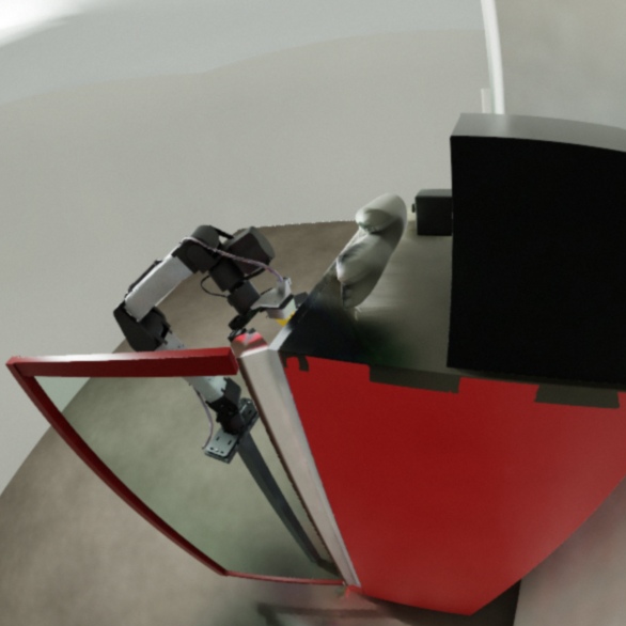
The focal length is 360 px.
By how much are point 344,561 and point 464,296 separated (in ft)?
3.652

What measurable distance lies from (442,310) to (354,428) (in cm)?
22.0

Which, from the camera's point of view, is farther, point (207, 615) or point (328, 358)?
point (207, 615)

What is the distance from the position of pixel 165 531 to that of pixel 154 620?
102.5 centimetres

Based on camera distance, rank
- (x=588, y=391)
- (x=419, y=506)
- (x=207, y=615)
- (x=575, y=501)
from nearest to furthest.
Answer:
(x=588, y=391) → (x=575, y=501) → (x=419, y=506) → (x=207, y=615)

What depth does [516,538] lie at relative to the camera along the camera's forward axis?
0.555 meters

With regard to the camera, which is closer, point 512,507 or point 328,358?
point 328,358

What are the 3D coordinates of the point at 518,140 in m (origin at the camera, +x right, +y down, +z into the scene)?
(0.163, -0.140, 0.229)

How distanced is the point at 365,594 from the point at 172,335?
61.46 inches

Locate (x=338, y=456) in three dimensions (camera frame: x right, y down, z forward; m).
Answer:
(0.042, 0.249, 0.584)

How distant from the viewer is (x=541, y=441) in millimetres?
384

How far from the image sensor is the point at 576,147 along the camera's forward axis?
209 millimetres

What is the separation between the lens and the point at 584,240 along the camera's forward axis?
246 millimetres

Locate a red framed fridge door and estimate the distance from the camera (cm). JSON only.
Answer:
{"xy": [185, 478], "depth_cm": 74.8}

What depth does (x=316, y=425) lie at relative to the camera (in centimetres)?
55.0

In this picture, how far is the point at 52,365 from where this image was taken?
573 mm

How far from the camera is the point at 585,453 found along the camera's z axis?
1.188ft

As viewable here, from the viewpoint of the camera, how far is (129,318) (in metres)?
0.669
